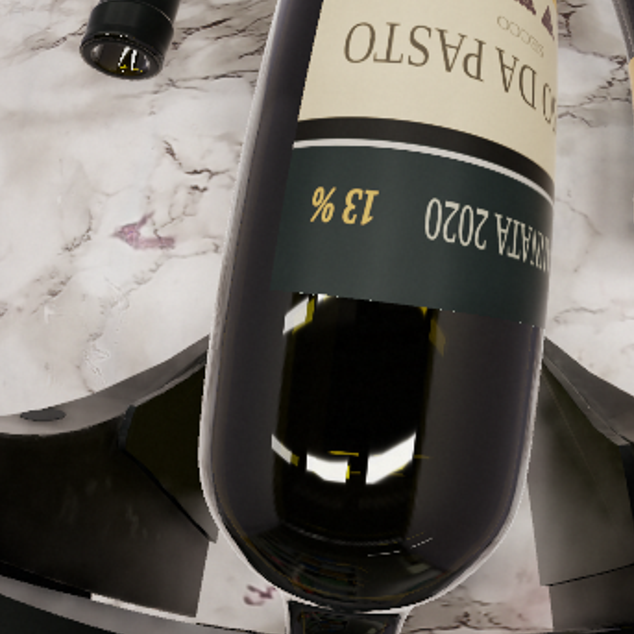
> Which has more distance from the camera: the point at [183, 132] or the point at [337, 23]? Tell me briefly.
Probably the point at [183, 132].
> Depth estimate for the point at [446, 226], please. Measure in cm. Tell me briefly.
Looks like 8.6 centimetres.
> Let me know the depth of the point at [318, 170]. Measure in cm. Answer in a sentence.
I'd say 9.1 centimetres.
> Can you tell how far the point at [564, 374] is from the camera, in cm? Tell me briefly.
Close to 10.3 centimetres.
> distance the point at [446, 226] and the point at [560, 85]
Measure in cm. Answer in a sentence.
I'd say 13.4 centimetres.
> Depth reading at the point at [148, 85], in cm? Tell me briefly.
Around 20.1 centimetres.
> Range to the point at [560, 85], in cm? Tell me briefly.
About 17.5 centimetres from the camera.
